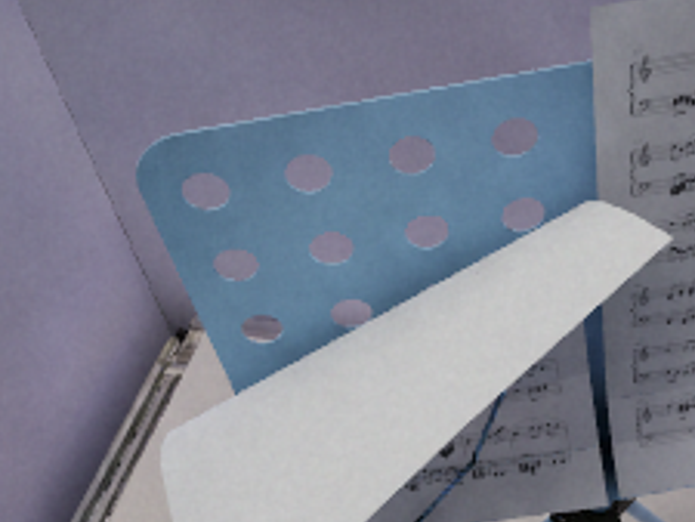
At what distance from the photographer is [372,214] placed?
418 mm

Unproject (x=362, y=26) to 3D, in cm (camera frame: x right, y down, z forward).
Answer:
(1.6, -21.2, 88.8)

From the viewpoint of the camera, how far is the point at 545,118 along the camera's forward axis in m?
0.386

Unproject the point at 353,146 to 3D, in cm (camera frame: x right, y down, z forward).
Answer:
(0.3, -4.6, 39.4)

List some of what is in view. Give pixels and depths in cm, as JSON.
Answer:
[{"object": "light blue music stand", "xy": [375, 220], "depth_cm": 42.1}, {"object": "sheet music page", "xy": [347, 433], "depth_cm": 35.9}]

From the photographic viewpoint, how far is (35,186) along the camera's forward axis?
3.373 ft

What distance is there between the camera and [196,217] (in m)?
0.417

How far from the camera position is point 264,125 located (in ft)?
1.266

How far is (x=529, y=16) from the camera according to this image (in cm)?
82.8

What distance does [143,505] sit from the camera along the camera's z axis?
109.3 centimetres

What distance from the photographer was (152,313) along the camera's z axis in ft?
4.178
